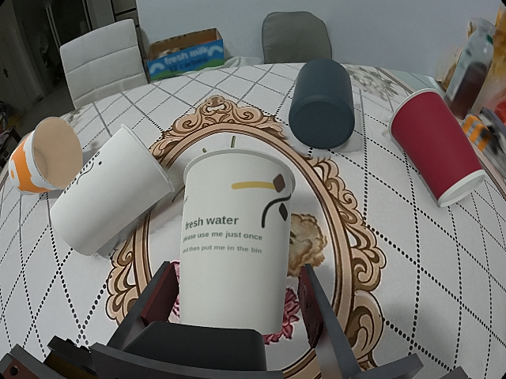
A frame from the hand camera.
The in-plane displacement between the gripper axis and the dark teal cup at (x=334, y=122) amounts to eight centimetres right and nine centimetres up.
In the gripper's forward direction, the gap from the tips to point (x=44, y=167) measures nine centimetres.
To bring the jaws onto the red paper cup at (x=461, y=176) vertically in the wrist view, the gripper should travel six centimetres up.
